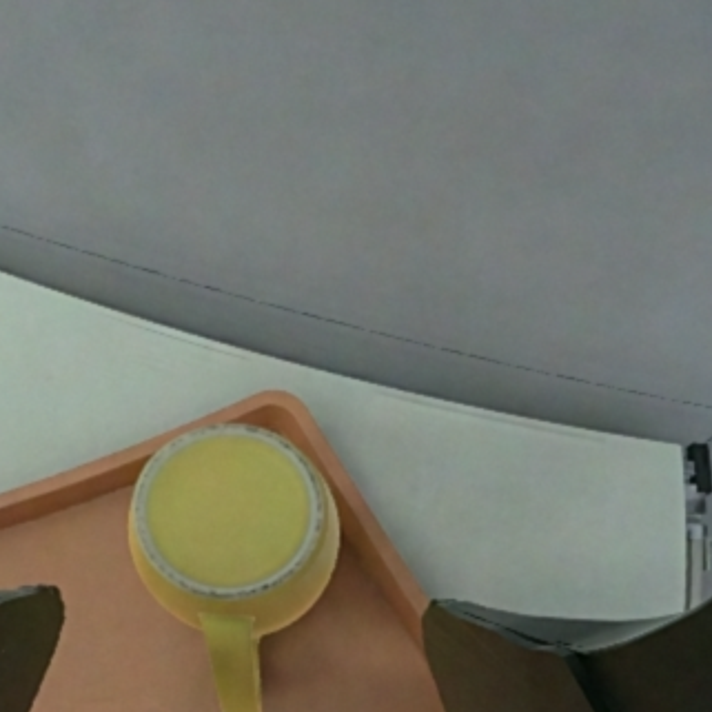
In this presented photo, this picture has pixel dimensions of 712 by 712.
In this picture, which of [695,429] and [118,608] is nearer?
[118,608]

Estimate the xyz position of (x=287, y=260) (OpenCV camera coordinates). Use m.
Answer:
(-0.040, -0.055, 0.301)

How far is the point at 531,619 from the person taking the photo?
90 mm

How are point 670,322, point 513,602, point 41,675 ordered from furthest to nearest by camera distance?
point 670,322, point 513,602, point 41,675

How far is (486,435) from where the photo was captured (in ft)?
1.027

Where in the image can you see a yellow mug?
(234,575)

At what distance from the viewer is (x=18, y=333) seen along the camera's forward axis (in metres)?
0.290

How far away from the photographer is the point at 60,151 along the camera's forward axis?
0.844ft

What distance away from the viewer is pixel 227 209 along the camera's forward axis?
27.5 centimetres

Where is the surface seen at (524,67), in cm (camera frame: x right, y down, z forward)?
(7.1, -10.8, 17.8)

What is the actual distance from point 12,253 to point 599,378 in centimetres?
46.4

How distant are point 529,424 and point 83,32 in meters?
0.332

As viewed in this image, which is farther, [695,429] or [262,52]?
[695,429]

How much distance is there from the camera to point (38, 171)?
275mm

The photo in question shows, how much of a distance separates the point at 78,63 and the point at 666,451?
429 millimetres

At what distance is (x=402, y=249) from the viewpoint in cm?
27.6

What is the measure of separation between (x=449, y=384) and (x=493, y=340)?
0.209 feet

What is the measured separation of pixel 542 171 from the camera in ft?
0.718
